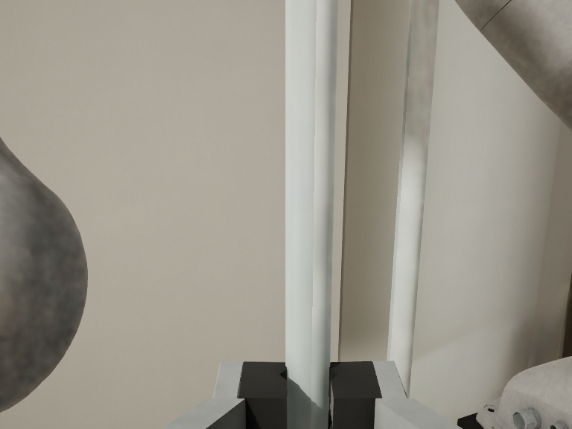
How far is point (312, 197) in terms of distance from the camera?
118mm

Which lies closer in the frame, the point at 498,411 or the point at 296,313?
the point at 296,313

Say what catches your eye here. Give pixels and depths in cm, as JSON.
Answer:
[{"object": "white pole", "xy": [402, 319], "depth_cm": 23.2}]

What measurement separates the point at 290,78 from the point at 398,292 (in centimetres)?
13.4

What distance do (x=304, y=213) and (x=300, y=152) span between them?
12mm

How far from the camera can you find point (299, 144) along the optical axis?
0.116 m

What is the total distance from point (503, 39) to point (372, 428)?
0.478 meters

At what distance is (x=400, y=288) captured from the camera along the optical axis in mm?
229

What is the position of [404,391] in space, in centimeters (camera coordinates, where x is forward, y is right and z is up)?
(12.2, 2.3, -3.5)

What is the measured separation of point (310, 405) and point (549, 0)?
46.1 centimetres

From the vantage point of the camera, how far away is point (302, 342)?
0.127 meters

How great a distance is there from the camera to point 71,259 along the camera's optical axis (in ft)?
0.809

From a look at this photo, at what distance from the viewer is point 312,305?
0.124m

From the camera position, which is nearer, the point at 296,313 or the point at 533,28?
the point at 296,313

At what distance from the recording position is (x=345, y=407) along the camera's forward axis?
121 mm

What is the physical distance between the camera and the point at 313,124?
0.114 m

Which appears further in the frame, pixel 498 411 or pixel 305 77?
pixel 498 411

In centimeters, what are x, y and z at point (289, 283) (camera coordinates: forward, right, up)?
(12.5, 0.1, -1.4)
